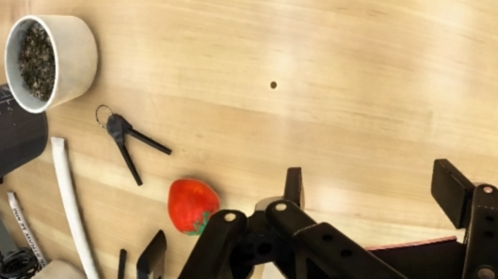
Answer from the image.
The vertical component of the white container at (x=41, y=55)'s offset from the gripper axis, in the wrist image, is seventy-two millimetres up.
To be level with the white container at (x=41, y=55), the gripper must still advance forty-three millimetres.
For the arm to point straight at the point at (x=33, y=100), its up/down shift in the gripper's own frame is thirty-five millimetres up.
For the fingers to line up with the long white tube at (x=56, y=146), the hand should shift two hundred eighty-nine millimetres to the left.
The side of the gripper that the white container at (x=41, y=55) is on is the left.
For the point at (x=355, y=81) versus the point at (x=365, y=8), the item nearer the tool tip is the point at (x=355, y=81).
